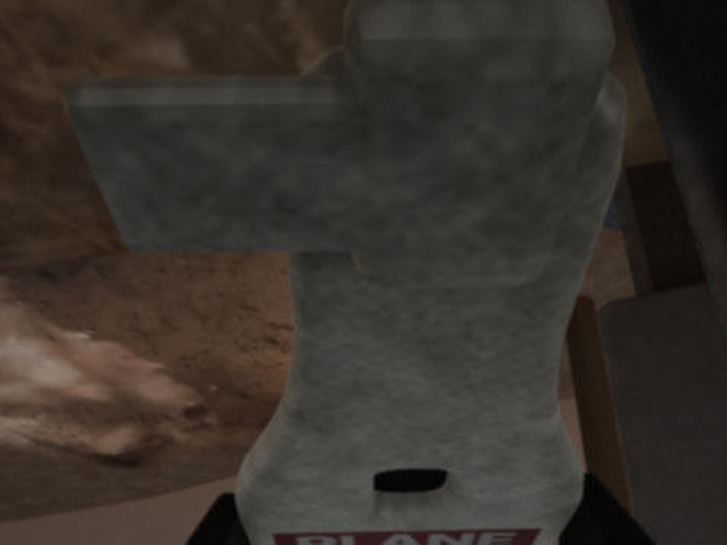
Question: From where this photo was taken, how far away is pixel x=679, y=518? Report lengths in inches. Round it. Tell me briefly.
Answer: It's 13 inches away.

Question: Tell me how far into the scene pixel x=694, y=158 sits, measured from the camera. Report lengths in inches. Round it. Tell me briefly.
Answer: Roughly 3 inches.

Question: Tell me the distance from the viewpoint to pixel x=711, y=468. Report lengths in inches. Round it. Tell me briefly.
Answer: It's 13 inches away.

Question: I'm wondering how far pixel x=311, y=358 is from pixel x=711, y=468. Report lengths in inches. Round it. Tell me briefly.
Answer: Looks like 13 inches.

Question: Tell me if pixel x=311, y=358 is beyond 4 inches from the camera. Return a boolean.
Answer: false

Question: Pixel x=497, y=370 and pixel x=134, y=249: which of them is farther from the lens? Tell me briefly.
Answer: Probably pixel x=497, y=370.

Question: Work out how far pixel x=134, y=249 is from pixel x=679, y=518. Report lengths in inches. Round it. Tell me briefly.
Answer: 14 inches

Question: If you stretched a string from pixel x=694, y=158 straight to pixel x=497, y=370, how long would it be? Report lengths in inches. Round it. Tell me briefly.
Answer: Close to 1 inch.

